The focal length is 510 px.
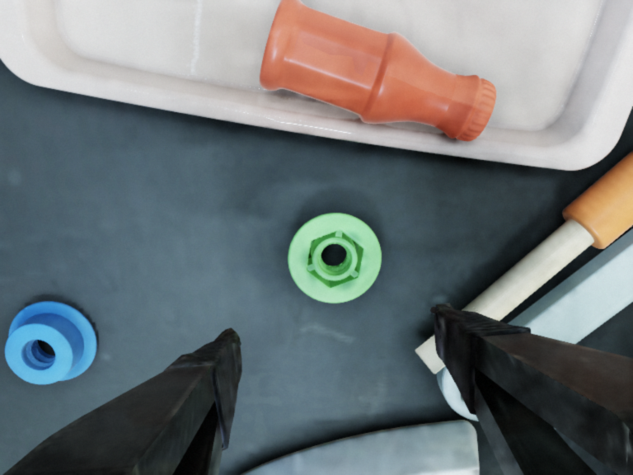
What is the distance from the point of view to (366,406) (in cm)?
21.4

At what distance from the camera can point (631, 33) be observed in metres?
0.170

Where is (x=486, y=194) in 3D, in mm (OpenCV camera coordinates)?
(65, -17, 194)

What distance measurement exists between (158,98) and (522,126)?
5.12 inches

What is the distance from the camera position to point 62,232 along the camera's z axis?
193mm

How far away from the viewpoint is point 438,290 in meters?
0.203

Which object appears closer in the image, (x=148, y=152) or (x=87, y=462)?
(x=87, y=462)

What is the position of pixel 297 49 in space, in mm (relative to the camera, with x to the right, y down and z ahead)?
(-6, -57, 152)

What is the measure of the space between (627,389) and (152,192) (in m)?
0.162

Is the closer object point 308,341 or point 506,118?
point 506,118

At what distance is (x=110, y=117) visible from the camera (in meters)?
0.184

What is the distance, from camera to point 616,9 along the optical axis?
173 mm

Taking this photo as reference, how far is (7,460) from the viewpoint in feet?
0.708

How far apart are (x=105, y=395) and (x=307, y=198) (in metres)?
0.118

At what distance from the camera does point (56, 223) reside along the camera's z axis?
0.192 meters

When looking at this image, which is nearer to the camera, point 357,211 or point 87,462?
point 87,462

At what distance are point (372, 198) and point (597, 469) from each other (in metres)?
0.161

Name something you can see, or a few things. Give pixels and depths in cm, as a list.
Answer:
- blue ring shaped toy (34, 326): 18.7 cm
- green ring shaped toy (305, 274): 18.5 cm
